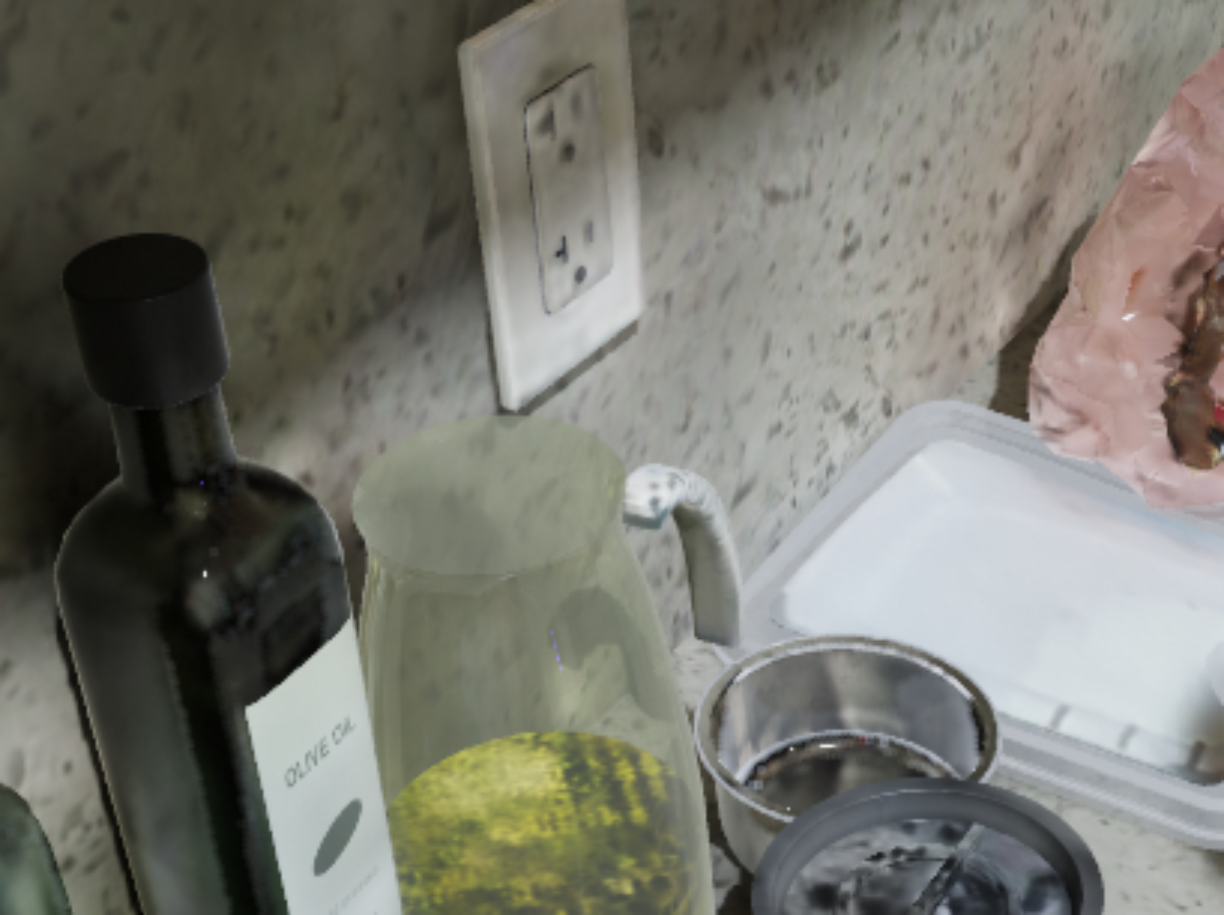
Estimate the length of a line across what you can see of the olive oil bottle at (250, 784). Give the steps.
Actual size ≈ 6.6 cm
Endpoints: (114, 808), (376, 763)
Size in pixels = √((376 - 114)² + (808 - 763)²) = 266 px
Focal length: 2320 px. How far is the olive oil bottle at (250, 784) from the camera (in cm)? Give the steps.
Distance from the camera = focal length × actual size / size in pixels = 2320 × 6.6 / 266 = 57.6 cm
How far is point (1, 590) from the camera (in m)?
0.555
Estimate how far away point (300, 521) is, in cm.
54.9
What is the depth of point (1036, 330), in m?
1.010
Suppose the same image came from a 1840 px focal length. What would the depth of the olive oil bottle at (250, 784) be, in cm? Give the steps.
Distance from the camera = focal length × actual size / size in pixels = 1840 × 6.6 / 266 = 45.7 cm
